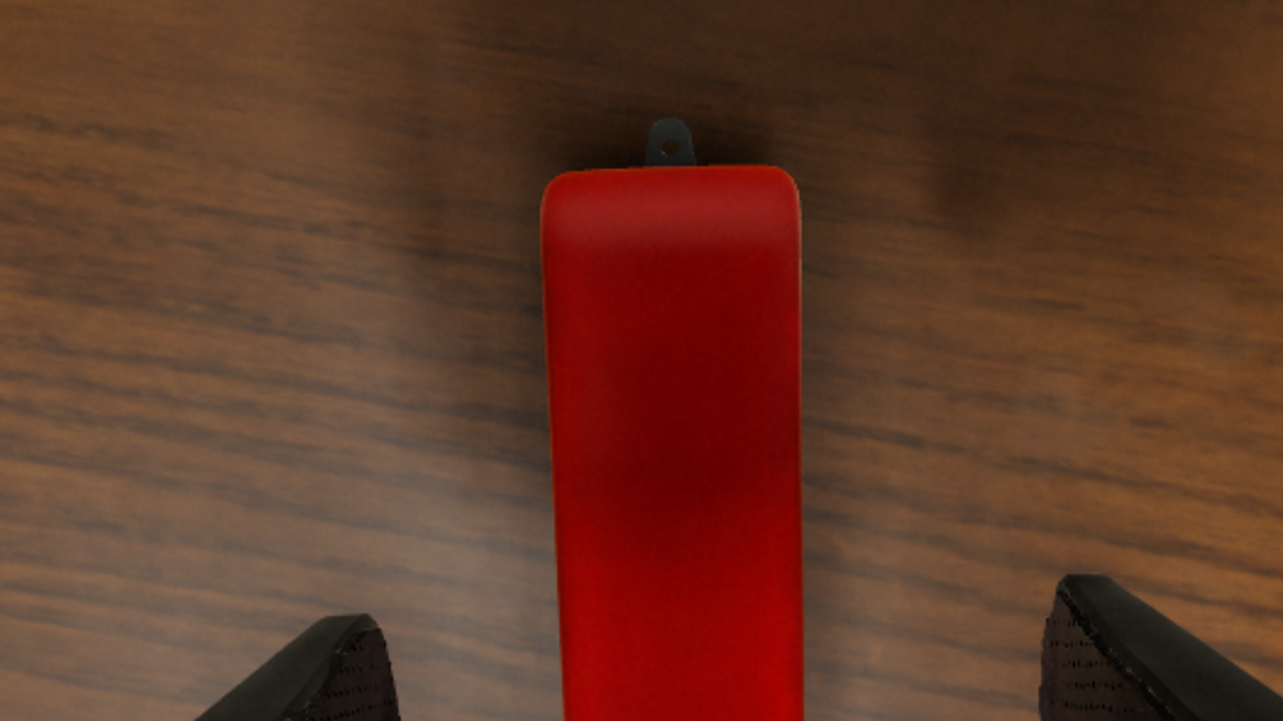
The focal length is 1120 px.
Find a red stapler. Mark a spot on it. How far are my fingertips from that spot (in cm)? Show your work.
Where the fingertips would meet: pixel (711, 640), depth: about 9.4 cm
Red stapler: pixel (656, 683), depth: about 9.7 cm
Ahead = object depth - fingertip depth = 9.7 - 9.4 = 0.3 cm
Right of the fingertips: about -0.5 cm
Down from the fingertips: about 0.5 cm
Total distance = sqrt(ahead^2 + right^2 + down^2) = sqrt(0.3^2 + (-0.5)^2 + 0.5^2) = 0.8 cm
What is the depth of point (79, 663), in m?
0.134
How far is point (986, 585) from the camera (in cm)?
13.2
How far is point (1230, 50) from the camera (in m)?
0.124
